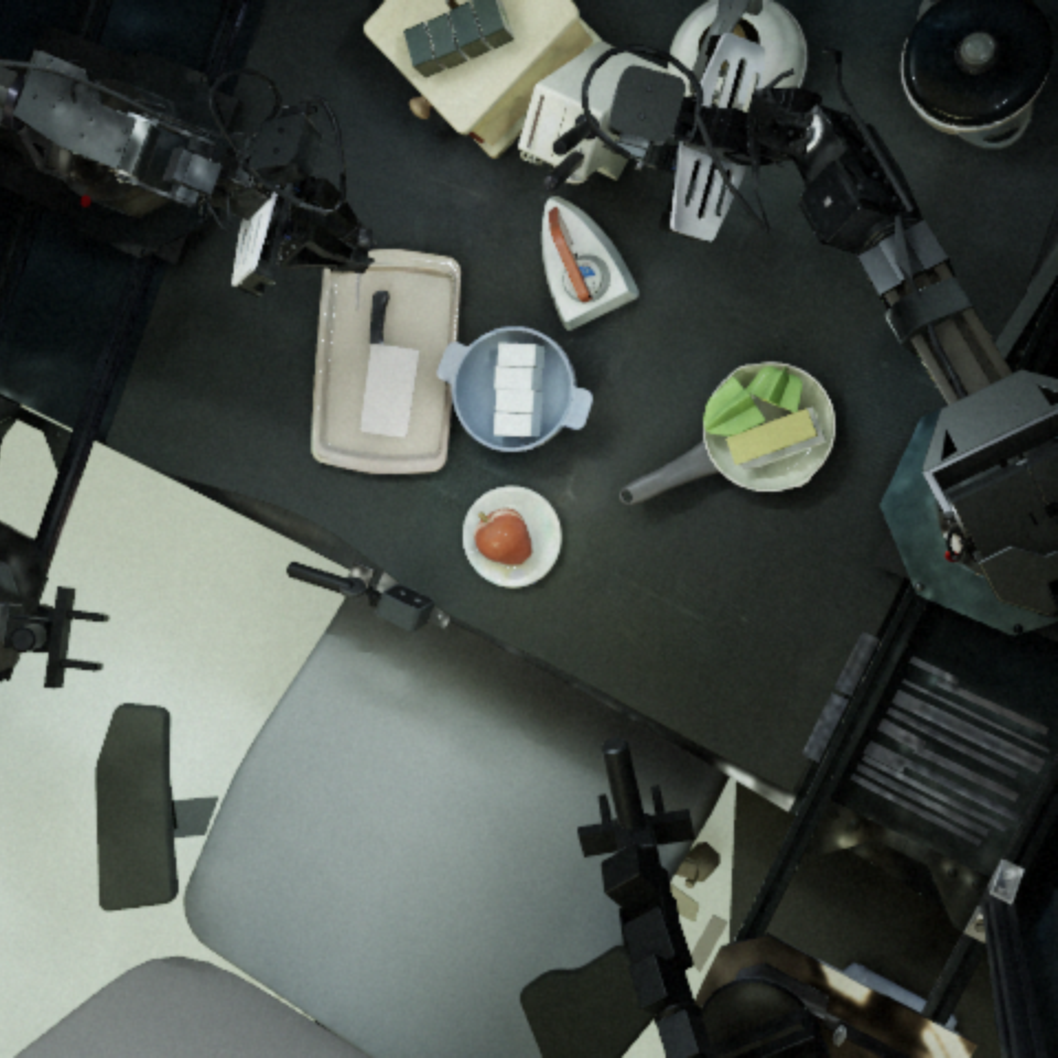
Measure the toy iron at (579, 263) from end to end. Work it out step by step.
Actual size: about 12.2 cm
Opposite edges: (548, 200), (605, 314)
Size in the image = sqrt((605 - 548)^2 + (314 - 200)^2) = 127 px
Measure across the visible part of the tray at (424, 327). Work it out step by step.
Actual size: about 22.8 cm
Opposite edges: (377, 473), (394, 249)
Size in the image = sqrt((394 - 377)^2 + (473 - 249)^2) = 225 px
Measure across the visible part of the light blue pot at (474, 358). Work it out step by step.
Actual size: about 12.2 cm
Opposite edges: (456, 413), (570, 359)
Size in the image = sqrt((570 - 456)^2 + (413 - 359)^2) = 126 px
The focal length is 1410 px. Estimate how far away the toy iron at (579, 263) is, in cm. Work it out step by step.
Distance from the camera = focal length * actual size / size in the image = 1410 * 12.2 / 127 = 135.4 cm
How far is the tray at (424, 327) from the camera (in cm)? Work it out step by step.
Distance from the camera = focal length * actual size / size in the image = 1410 * 22.8 / 225 = 142.9 cm
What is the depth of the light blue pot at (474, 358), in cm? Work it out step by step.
Distance from the camera = focal length * actual size / size in the image = 1410 * 12.2 / 126 = 136.5 cm
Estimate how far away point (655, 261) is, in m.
1.343
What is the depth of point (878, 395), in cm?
127.3
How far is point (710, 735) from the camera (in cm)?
134.0
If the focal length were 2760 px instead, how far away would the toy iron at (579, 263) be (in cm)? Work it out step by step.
Distance from the camera = focal length * actual size / size in the image = 2760 * 12.2 / 127 = 265.1 cm
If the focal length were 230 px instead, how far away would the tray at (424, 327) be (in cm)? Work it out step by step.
Distance from the camera = focal length * actual size / size in the image = 230 * 22.8 / 225 = 23.3 cm
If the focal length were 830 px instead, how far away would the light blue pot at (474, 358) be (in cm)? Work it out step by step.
Distance from the camera = focal length * actual size / size in the image = 830 * 12.2 / 126 = 80.4 cm
